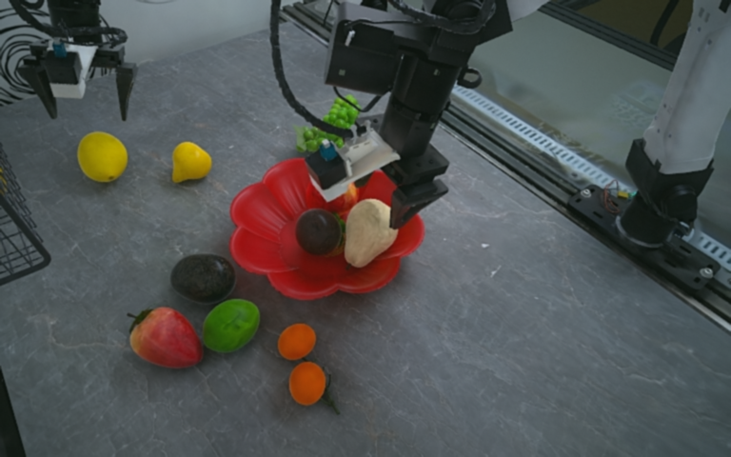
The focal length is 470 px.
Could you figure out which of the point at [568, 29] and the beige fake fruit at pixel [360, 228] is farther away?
The point at [568, 29]
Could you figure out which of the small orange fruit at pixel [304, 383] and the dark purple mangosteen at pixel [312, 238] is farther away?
The dark purple mangosteen
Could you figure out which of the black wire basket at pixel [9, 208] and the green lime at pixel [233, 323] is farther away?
The green lime
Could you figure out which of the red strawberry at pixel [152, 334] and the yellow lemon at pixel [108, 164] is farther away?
The yellow lemon
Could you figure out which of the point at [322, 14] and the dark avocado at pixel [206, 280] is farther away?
The point at [322, 14]
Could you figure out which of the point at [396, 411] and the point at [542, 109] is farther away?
The point at [542, 109]
